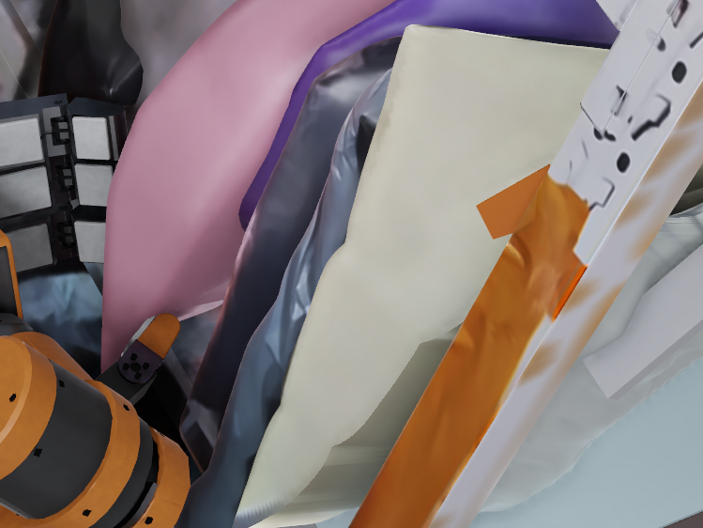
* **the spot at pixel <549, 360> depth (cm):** 107.6
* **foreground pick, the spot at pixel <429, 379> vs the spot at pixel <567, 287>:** spot at pixel <567, 287>
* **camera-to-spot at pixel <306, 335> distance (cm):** 116.7
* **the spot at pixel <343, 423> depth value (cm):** 119.5
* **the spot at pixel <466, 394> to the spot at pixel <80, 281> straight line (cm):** 52.9
